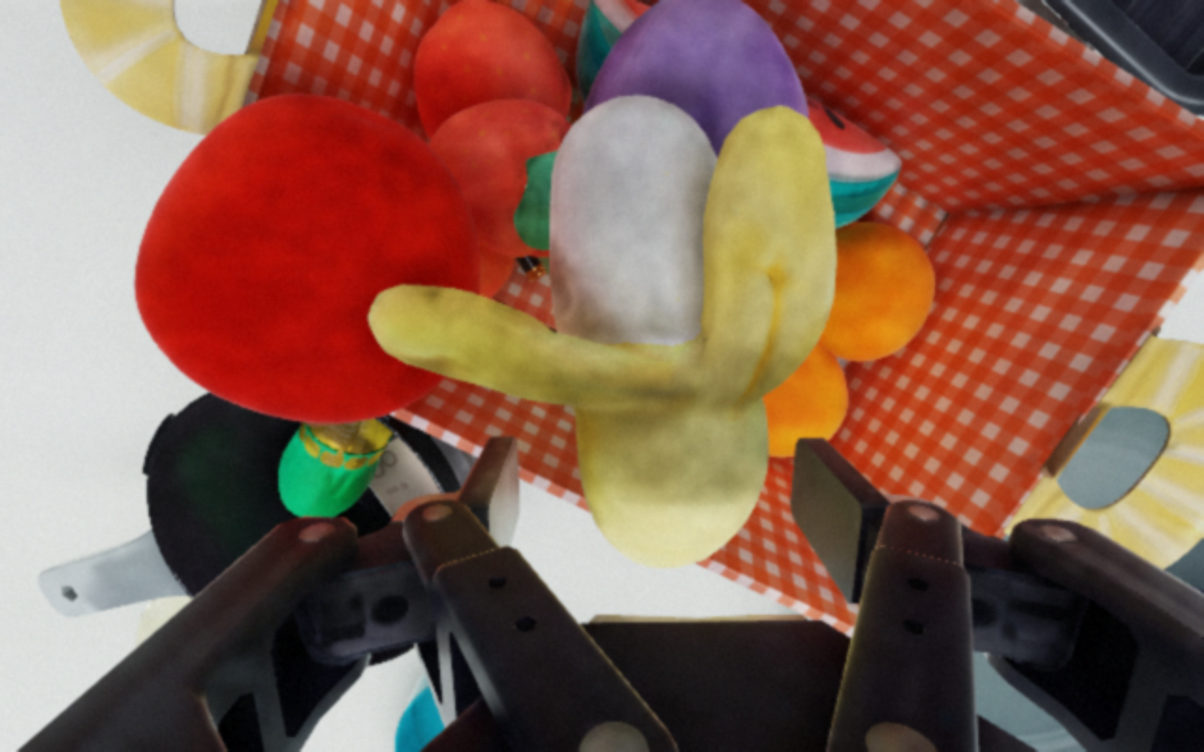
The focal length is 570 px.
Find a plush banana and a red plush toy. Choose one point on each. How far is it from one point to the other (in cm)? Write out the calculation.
Plush banana: pixel (655, 395), depth ≈ 10.7 cm
Red plush toy: pixel (237, 313), depth ≈ 11.6 cm
Gap across the image ≈ 8.6 cm
Depth gap = 11.6 − 10.7 = 0.9 cm
Total distance = √(gap across the image² + depth gap²) = √(8.6² + 0.9²) = 8.6 cm
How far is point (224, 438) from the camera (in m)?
0.229
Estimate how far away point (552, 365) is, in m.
0.101
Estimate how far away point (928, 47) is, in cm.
16.7
